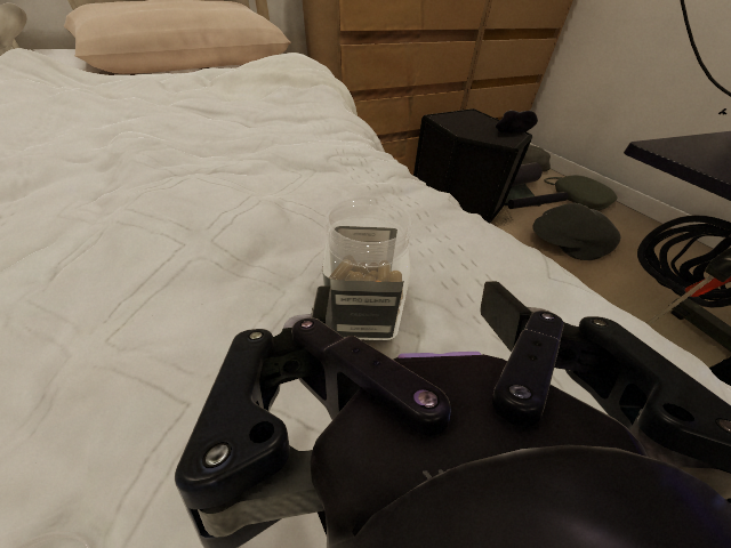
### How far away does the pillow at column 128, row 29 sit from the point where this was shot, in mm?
883 millimetres

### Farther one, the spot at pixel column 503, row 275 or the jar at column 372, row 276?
the spot at pixel column 503, row 275

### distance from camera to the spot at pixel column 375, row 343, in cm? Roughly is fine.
26 centimetres

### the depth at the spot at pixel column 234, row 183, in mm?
387 millimetres

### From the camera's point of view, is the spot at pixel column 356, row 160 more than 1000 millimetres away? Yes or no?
no

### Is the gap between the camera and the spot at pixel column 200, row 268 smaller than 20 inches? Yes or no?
yes

